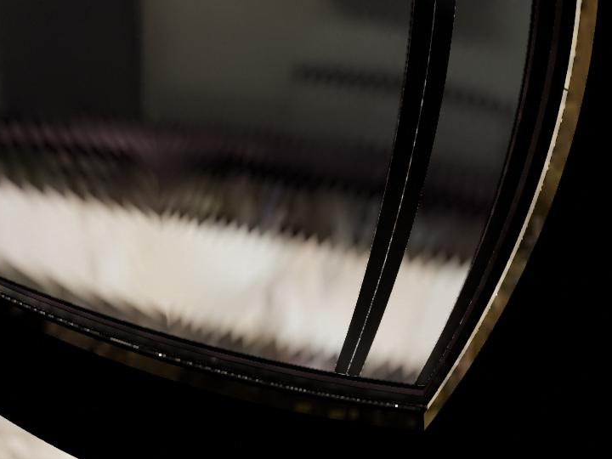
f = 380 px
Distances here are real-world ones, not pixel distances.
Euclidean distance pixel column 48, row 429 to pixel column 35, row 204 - 1.062 m
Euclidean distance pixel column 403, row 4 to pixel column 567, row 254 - 0.394 m
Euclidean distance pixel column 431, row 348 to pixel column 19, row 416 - 1.569 m
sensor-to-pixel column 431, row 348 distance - 0.647 m
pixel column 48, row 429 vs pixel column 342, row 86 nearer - pixel column 342, row 86
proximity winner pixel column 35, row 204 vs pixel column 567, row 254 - pixel column 567, row 254
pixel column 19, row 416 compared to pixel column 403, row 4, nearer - pixel column 403, row 4
